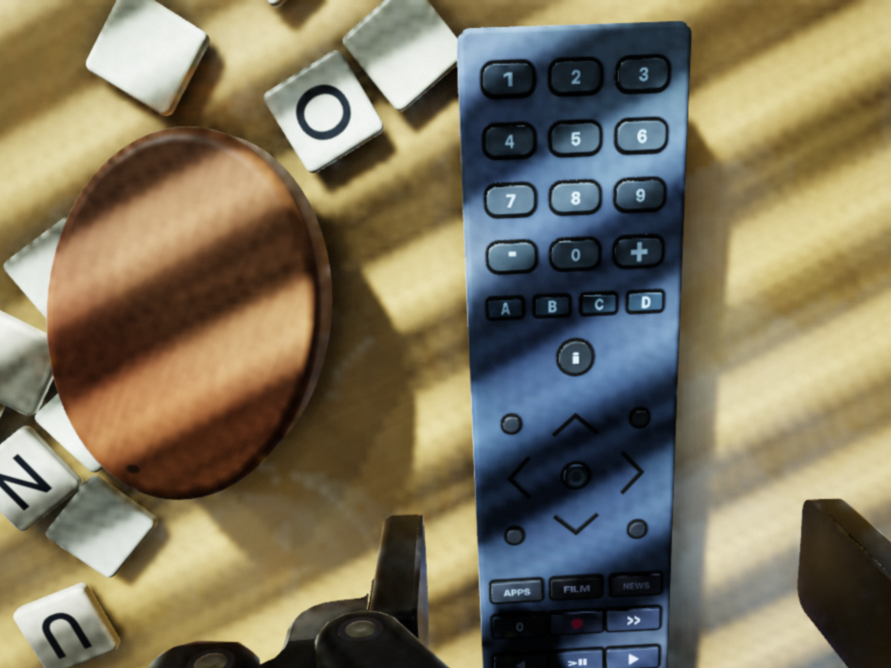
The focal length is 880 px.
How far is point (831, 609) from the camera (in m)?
0.15
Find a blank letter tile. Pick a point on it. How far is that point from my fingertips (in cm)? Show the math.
Where the fingertips would meet: at (604, 537), depth ≈ 17.0 cm
Blank letter tile: at (417, 36), depth ≈ 17.9 cm
Forward = object depth − fingertip depth = 17.9 − 17.0 = 0.9 cm
Right of the fingertips ≈ -3.7 cm
Down from the fingertips ≈ -10.0 cm
Distance = √(forward² + right² + down²) = √(0.9² + (-3.7)² + (-10.0)²) = 10.7 cm
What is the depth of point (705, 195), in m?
0.20
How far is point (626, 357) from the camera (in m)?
0.18
